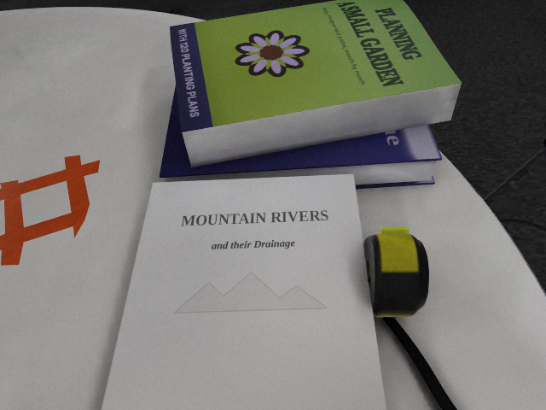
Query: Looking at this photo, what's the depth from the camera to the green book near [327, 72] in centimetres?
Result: About 44.3 cm from the camera.
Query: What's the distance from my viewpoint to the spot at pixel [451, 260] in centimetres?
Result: Close to 39.8 cm.
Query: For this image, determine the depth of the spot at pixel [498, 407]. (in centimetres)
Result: Depth: 32.2 cm.
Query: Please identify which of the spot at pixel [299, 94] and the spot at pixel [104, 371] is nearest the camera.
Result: That would be the spot at pixel [104, 371].
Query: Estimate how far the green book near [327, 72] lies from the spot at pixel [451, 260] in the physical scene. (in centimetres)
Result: That's roughly 20.4 cm.
